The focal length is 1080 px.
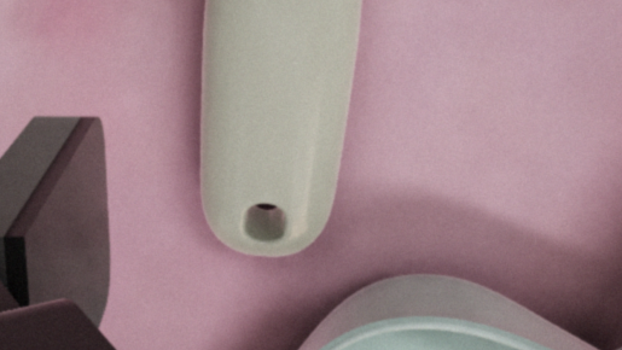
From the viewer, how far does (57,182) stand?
93 millimetres

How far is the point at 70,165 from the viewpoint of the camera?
99mm

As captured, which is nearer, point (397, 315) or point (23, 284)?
point (23, 284)

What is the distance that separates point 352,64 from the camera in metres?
0.206

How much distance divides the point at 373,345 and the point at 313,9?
0.092m

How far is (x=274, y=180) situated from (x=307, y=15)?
0.125ft

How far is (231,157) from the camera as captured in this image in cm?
21.4

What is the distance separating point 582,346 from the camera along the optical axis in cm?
23.7

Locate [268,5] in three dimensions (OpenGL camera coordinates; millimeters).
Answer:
(-8, 30, -192)

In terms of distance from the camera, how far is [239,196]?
0.719ft

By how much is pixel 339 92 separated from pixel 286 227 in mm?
34

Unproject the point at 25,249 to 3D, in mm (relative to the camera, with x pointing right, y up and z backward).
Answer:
(-22, -6, -82)

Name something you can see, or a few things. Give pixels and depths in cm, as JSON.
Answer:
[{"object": "green lint roller", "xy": [296, 139], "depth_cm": 21.0}]

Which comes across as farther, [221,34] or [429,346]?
[429,346]

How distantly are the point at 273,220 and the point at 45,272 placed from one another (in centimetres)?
14.8

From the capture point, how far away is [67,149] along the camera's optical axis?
0.102m

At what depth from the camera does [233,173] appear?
21.6 centimetres
